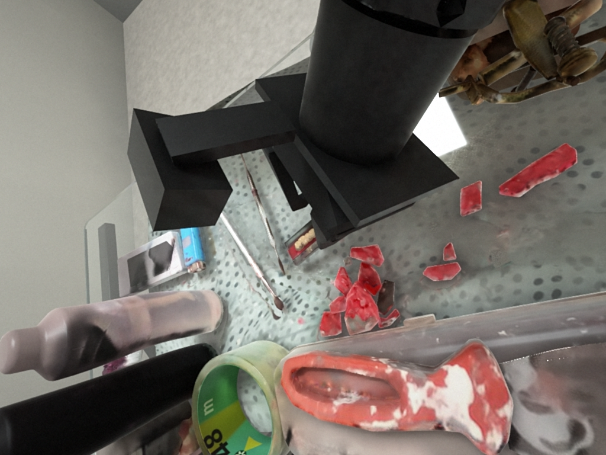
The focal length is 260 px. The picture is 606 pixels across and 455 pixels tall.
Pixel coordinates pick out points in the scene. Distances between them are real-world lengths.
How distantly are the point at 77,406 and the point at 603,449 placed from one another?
0.894 ft

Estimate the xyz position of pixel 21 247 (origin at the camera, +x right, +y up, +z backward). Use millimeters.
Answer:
(-1415, -100, -1298)

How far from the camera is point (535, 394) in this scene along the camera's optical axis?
10.8 centimetres

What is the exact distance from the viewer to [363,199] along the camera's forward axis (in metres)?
0.111

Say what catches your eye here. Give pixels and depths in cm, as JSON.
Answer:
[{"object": "red wax strip", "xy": [523, 179], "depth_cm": 16.6}, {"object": "blue lighter", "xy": [190, 246], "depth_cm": 29.7}, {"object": "white rectangular block", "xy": [143, 265], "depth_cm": 33.4}, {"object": "plastic bottle", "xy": [109, 333], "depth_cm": 17.8}]

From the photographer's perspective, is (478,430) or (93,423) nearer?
(478,430)

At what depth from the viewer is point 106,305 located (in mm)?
189

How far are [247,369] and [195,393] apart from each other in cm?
6.1

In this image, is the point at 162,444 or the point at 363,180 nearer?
the point at 363,180

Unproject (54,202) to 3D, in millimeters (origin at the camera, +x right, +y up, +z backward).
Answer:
(-1423, 144, -1476)

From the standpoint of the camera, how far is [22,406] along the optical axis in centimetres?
15.7

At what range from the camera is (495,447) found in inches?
4.19

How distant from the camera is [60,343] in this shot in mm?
158

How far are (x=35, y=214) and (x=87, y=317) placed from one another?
1.778 metres

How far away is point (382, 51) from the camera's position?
3.23 inches

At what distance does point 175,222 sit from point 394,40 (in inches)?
3.75

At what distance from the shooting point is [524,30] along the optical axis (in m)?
0.121

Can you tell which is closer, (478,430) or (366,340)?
(478,430)
